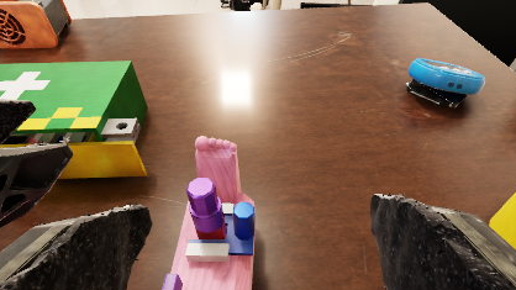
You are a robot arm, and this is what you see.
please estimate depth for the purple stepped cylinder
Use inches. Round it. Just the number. 6
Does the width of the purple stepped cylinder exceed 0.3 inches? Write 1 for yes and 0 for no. 1
